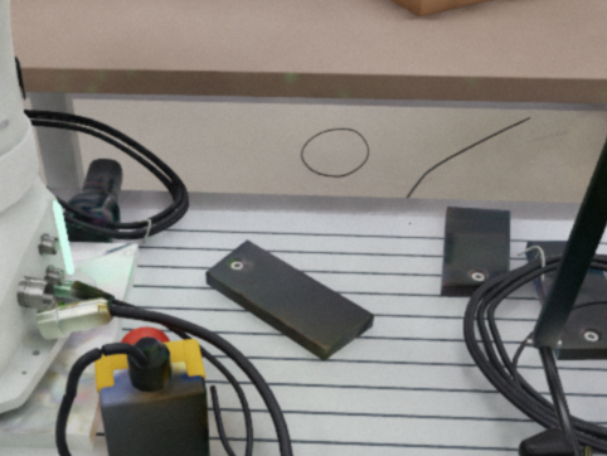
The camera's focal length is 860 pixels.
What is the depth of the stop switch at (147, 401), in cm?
54.9
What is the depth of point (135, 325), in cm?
72.4
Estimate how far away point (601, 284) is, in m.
0.75
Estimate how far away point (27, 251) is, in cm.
63.2
